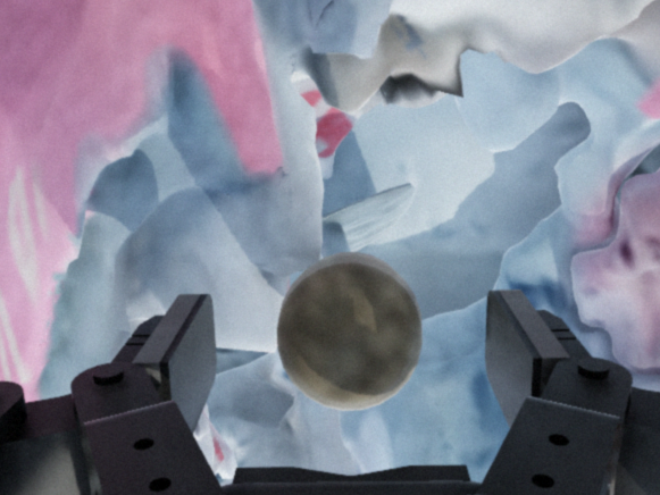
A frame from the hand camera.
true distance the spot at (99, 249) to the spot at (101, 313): 2 centimetres
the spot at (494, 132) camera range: 29 centimetres
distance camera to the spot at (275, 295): 20 centimetres
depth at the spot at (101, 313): 20 centimetres
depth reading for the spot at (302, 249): 19 centimetres
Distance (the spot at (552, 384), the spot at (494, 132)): 20 centimetres
